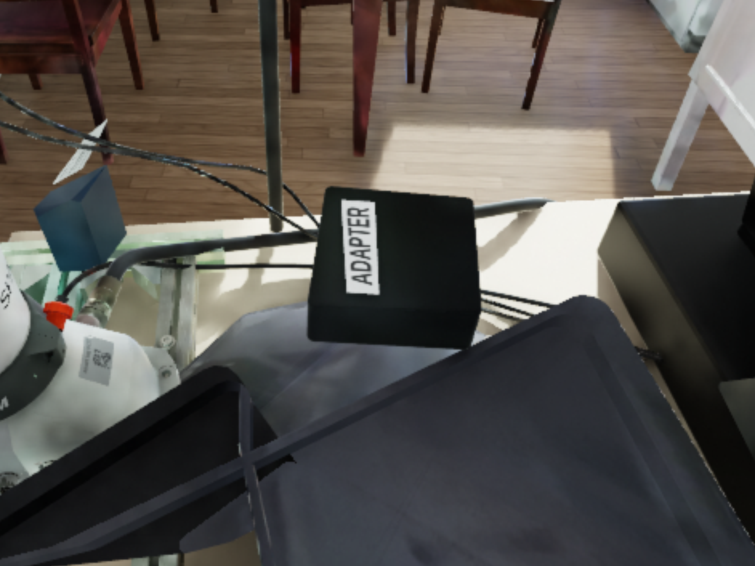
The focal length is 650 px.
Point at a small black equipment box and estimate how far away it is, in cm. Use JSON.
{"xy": [391, 255], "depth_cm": 51.0}
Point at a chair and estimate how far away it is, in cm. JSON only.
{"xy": [13, 16], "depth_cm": 201.3}
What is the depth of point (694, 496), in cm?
41.7
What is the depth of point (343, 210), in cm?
54.5
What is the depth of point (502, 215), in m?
0.844
